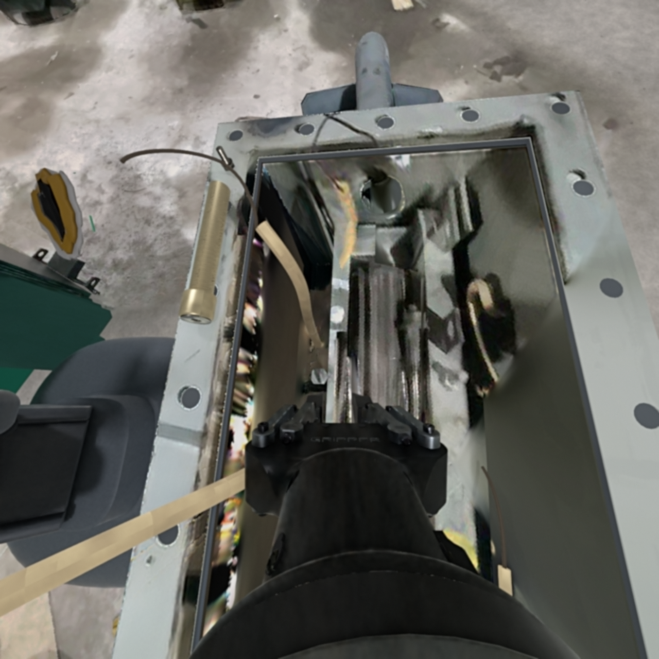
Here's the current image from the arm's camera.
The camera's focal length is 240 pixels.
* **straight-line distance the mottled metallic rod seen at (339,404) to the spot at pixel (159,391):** 54 cm
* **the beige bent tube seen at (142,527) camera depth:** 11 cm
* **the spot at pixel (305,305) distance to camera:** 24 cm
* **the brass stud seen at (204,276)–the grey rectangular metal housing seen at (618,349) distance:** 28 cm
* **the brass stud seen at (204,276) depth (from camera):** 17 cm
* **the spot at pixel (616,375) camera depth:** 15 cm
